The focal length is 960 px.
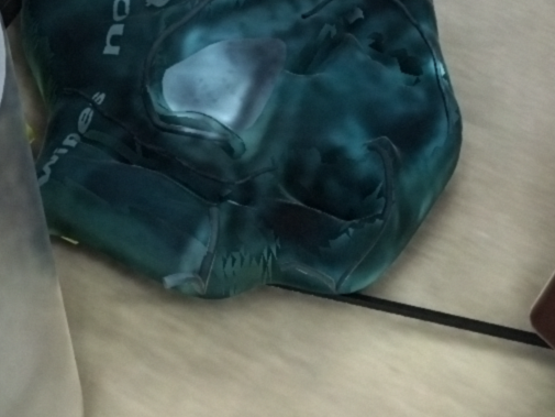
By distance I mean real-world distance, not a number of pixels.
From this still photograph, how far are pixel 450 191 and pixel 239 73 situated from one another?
0.087 metres

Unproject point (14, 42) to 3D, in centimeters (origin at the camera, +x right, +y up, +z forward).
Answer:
(-10.1, 6.4, 36.6)

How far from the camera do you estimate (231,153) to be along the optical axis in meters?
0.304

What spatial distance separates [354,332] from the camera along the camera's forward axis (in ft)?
1.009

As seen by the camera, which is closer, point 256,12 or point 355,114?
point 355,114

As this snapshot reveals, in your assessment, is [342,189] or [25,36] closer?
[342,189]

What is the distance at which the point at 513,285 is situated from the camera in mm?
322

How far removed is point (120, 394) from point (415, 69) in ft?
0.495

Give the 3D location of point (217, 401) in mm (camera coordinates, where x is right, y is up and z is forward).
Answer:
(-18, -58, 291)

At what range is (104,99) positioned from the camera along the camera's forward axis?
31.6cm

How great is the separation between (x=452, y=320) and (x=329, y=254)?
0.156ft

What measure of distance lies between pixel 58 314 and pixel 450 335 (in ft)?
0.452

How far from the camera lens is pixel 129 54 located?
1.067 feet

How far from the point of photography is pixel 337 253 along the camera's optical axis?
0.960 ft

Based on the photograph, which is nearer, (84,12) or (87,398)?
(87,398)

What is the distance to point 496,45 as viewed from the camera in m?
0.385

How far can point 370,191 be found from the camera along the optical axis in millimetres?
307
